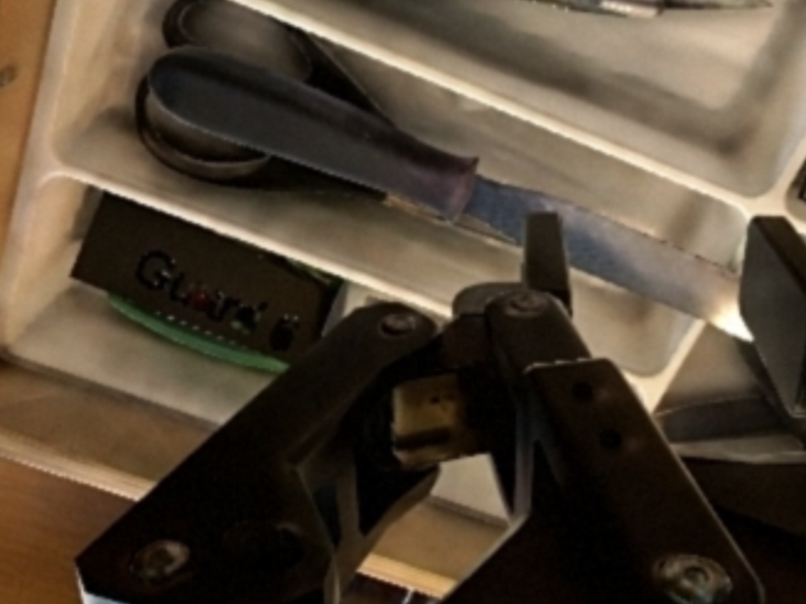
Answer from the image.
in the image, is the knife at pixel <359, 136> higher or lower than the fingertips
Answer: higher
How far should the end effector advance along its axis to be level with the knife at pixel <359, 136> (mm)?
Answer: 162
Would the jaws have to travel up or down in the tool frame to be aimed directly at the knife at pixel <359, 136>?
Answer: down
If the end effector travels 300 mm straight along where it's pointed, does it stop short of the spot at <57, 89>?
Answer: no
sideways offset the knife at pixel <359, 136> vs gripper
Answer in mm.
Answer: left 86
